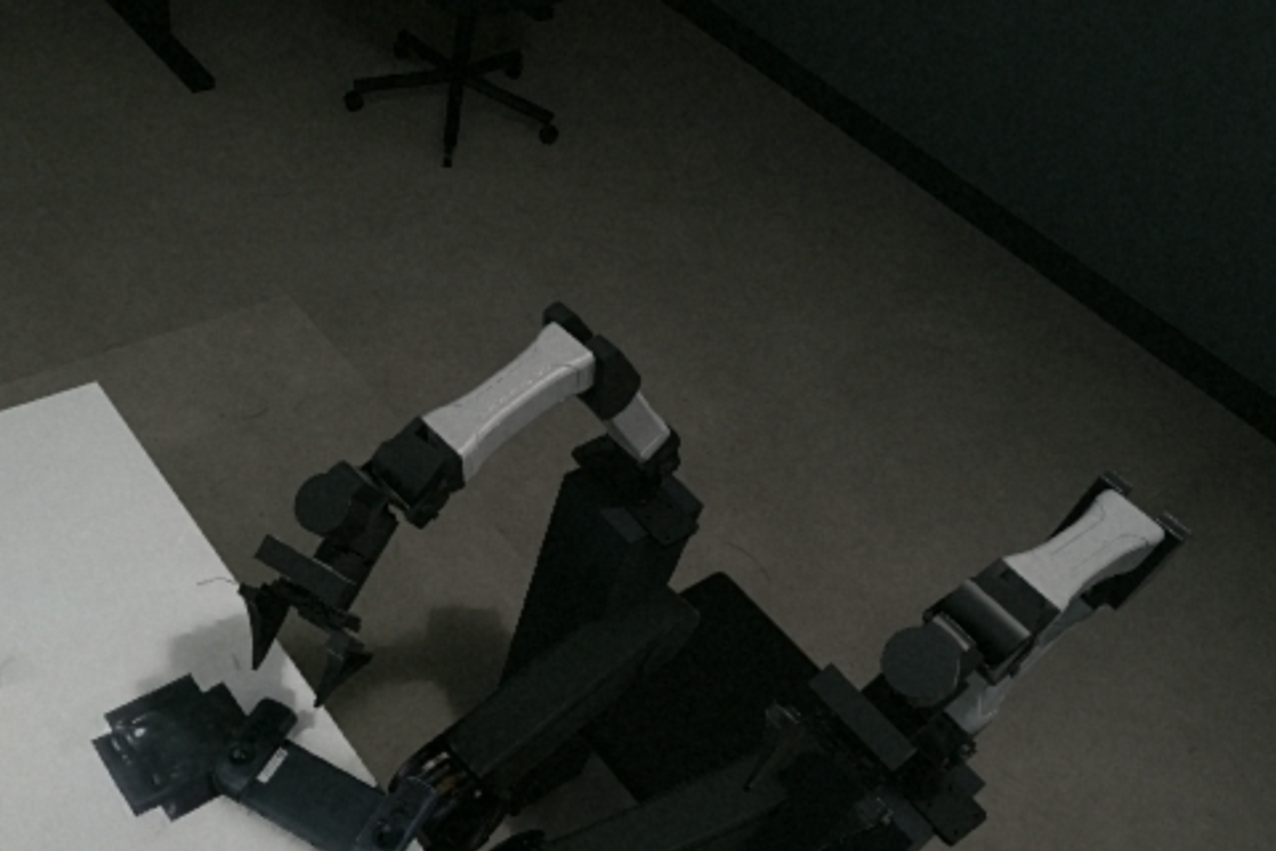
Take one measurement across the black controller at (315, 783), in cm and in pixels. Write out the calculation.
Real span ~ 22.2 cm
Endpoints: (231, 735), (412, 840)
Apparent span = sqrt((412 - 231)**2 + (840 - 735)**2) = 209 px
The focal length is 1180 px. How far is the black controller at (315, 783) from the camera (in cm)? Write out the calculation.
Distance from the camera = focal length * real span / apparent span = 1180 * 22.2 / 209 = 125.3 cm
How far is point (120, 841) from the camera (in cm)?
118.2
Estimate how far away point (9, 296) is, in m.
2.758
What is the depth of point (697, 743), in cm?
174.0
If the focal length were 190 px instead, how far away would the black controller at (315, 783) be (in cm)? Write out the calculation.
Distance from the camera = focal length * real span / apparent span = 190 * 22.2 / 209 = 20.2 cm
